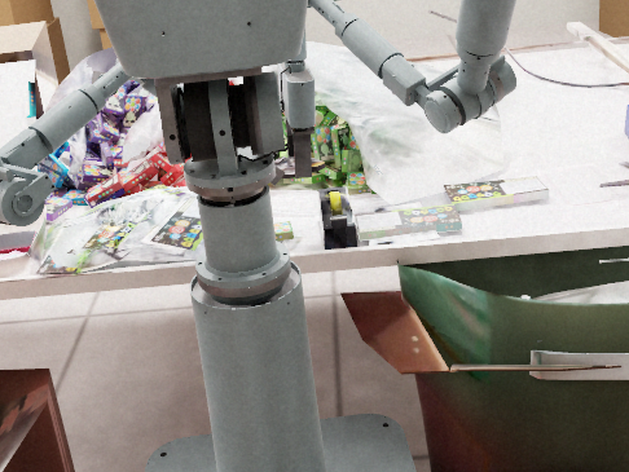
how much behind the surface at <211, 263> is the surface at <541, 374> By about 0.24 meters.
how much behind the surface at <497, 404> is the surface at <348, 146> By about 0.32 meters.
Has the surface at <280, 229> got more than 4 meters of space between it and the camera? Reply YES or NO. NO.
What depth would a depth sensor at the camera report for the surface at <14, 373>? 1.77 meters or so.
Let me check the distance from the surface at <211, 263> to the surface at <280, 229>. They're about 0.45 meters apart.
